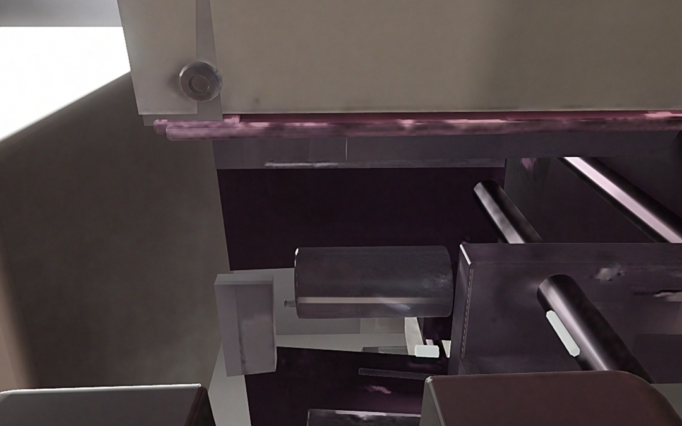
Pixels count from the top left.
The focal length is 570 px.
distance camera point (309, 209)
Round it. 0.69 meters
From where this photo was taken, how far away is point (491, 280)? Round it. 0.47 meters
What distance is point (46, 88) from the camera at? Round it. 0.60 meters
How far apart, point to point, are point (374, 314) and point (309, 209)? Round it. 0.15 meters
Depth reading at point (108, 163)? Round it. 0.62 meters
Find the real distance, not the image one, between point (491, 280) and point (25, 120). Round it. 0.41 meters
